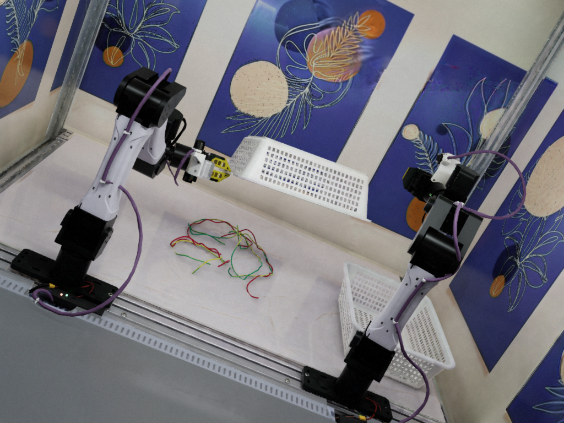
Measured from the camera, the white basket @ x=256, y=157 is 1.4 m away.
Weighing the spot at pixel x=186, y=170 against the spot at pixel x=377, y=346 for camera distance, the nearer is the spot at pixel x=377, y=346.
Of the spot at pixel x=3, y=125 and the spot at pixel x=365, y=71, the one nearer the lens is the spot at pixel x=3, y=125.
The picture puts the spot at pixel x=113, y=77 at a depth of 1.9 m.
